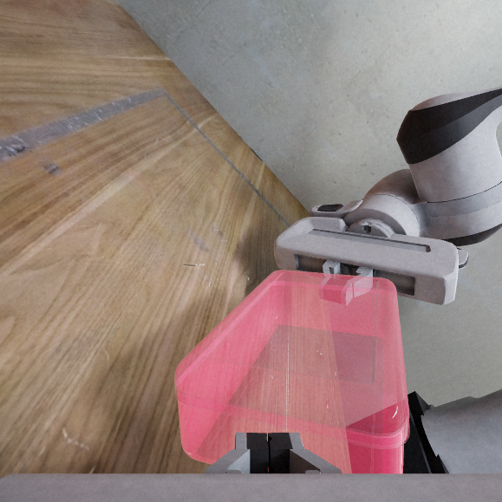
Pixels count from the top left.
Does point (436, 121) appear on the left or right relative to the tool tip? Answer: right
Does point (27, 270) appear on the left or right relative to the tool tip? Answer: left
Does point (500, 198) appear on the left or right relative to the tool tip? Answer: right
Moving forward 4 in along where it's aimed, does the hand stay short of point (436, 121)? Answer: yes
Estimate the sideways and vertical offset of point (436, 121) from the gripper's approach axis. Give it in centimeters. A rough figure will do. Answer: 20 cm to the right; 23 cm up
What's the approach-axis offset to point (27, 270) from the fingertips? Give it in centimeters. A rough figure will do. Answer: about 7 cm
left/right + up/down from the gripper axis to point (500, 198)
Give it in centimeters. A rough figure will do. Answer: 28 cm to the right; 15 cm up
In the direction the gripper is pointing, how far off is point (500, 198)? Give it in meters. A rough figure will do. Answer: about 0.24 m
